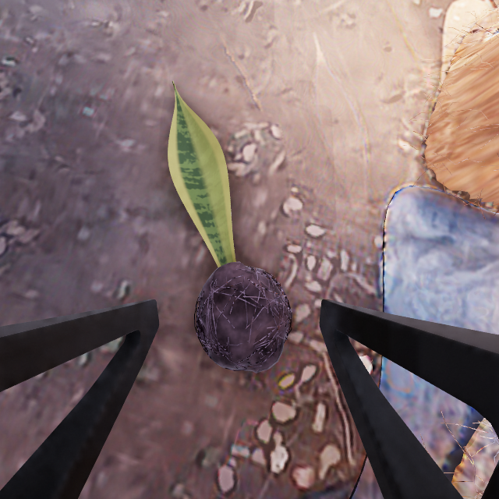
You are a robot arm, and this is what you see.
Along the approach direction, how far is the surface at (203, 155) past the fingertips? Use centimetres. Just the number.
6.2
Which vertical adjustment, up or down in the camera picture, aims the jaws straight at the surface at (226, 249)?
up
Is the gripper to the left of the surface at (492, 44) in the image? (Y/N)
Y
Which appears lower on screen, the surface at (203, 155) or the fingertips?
the fingertips
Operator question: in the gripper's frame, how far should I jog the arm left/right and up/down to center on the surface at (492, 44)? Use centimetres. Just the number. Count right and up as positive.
(16.2, 14.9)
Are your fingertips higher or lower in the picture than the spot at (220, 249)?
lower
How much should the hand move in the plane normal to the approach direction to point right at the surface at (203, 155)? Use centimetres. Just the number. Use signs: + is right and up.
(-2.6, 8.1)
